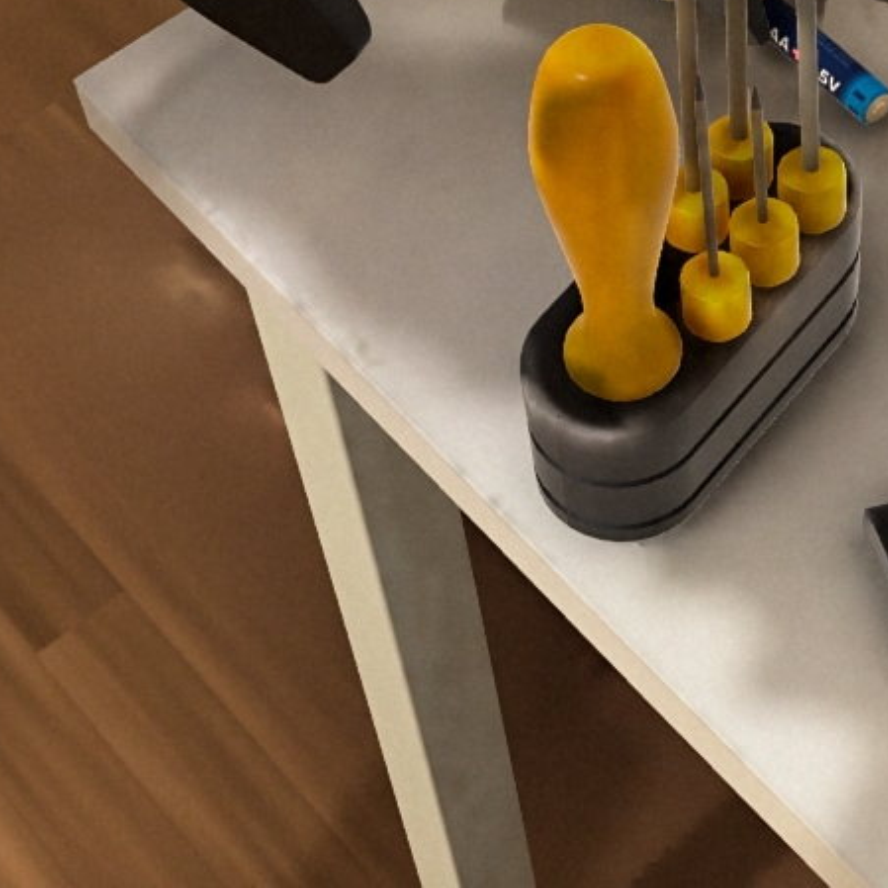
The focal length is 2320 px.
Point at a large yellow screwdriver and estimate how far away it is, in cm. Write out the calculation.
Location: (627, 145)
Opposite edges: (546, 213), (670, 211)
Apparent size = sqrt((670 - 546)^2 + (213 - 211)^2) = 124 px
Actual size ≈ 2.4 cm
Distance = focal length * actual size / apparent size = 2320 * 2.4 / 124 = 44.9 cm
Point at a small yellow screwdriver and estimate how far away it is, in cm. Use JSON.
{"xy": [726, 281], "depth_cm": 49.6}
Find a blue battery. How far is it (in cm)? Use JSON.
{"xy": [853, 86], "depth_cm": 59.1}
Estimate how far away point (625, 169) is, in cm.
43.5
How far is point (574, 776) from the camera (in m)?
1.277
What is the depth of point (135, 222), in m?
1.581
